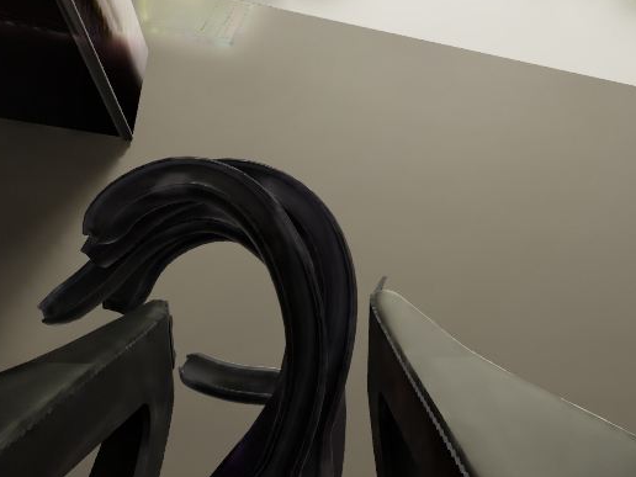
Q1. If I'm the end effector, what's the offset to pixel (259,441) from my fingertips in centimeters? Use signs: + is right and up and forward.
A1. [-0.4, -3.5, +1.0]

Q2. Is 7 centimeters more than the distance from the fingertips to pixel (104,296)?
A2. yes

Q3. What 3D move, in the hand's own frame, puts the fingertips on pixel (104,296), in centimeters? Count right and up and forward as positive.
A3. [-3.7, -1.0, +2.5]

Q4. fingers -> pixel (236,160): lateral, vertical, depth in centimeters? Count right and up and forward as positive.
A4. [-0.8, +2.0, +2.6]

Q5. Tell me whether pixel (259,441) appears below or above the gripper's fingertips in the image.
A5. below

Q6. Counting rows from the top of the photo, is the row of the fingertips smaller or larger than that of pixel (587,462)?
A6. smaller

